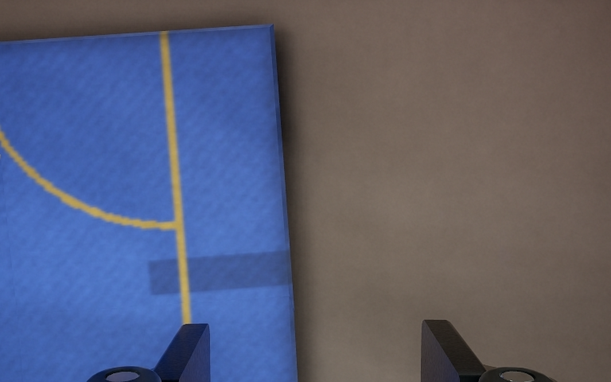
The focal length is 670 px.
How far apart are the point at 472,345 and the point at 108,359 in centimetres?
10.9

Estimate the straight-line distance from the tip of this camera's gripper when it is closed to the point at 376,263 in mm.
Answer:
57

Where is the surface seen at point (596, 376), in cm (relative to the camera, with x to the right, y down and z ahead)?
(9.0, 5.7, 20.9)

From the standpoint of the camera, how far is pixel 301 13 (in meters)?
0.198

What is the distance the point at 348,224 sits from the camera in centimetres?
20.3

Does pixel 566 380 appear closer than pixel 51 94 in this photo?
No

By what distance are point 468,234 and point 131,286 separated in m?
0.101

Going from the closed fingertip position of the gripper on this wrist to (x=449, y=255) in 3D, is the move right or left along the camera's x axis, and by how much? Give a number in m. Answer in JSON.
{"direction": "right", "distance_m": 0.041}

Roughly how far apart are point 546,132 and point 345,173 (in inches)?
2.44

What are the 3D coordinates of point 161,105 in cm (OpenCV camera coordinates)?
(-4.1, -2.4, 19.0)

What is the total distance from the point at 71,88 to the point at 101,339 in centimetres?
7.2

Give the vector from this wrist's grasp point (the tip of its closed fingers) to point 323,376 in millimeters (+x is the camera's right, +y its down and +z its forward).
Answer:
(3, 18, 52)

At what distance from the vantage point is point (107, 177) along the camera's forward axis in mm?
191

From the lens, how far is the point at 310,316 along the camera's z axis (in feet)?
0.672

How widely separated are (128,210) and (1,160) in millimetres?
38

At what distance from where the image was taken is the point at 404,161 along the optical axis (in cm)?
20.2

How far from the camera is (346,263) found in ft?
0.669

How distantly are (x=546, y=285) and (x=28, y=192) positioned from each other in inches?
6.12

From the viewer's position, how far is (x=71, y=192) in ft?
0.625

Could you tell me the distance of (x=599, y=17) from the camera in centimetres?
20.1

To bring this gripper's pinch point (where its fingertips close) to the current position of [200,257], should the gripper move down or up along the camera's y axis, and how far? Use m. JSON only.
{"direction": "up", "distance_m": 0.020}

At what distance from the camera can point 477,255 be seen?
20.5 centimetres

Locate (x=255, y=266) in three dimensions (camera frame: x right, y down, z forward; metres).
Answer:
(-0.014, 0.022, 0.193)
